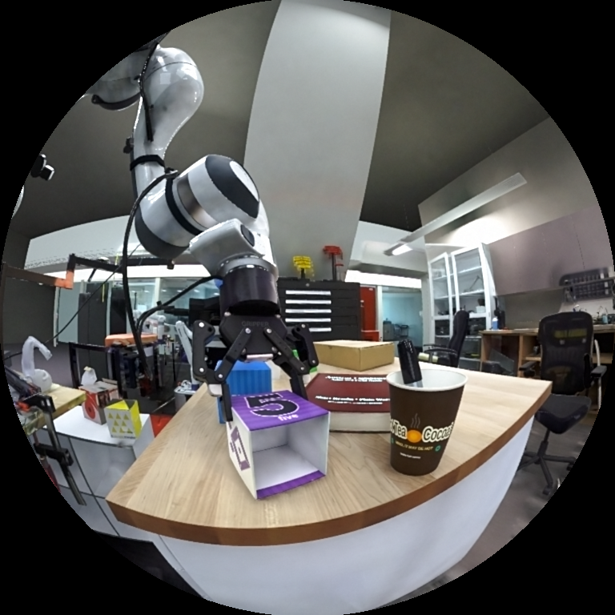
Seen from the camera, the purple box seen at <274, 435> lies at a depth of nine inches.
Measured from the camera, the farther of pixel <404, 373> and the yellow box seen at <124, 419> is the yellow box seen at <124, 419>.
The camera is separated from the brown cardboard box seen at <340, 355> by thirty-one inches.
